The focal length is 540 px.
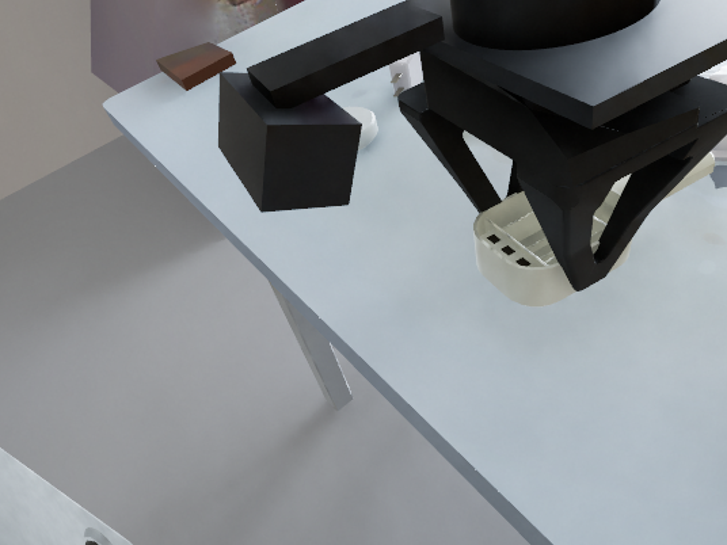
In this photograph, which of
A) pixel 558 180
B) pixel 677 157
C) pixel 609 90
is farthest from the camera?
pixel 677 157

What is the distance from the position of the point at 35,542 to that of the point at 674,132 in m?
0.214

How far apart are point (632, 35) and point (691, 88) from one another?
0.140 feet

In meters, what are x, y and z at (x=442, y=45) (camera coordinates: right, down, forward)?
(0.023, -0.068, 0.161)

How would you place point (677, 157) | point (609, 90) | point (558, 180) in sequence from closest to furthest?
point (609, 90) → point (558, 180) → point (677, 157)

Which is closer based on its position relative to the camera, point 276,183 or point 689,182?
point 276,183

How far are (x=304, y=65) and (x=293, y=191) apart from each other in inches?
1.24

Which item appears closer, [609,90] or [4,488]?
[609,90]

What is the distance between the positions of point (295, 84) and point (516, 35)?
0.199 ft

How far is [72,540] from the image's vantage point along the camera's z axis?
0.180m

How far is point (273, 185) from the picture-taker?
12.8 centimetres

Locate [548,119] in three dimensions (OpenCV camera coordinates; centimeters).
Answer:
(4.9, -4.0, 14.5)

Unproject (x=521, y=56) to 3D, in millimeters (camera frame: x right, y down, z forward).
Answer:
(41, -57, 142)

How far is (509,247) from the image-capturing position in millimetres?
217

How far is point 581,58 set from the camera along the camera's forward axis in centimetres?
13.4

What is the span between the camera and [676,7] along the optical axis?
0.142 metres

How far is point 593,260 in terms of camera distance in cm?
19.7

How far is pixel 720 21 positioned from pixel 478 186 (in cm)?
10.0

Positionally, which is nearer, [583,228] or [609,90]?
[609,90]

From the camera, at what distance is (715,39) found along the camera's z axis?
0.126m

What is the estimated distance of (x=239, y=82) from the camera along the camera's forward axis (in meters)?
0.144

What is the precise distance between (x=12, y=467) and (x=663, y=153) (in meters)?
0.220

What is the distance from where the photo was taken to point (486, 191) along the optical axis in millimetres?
223
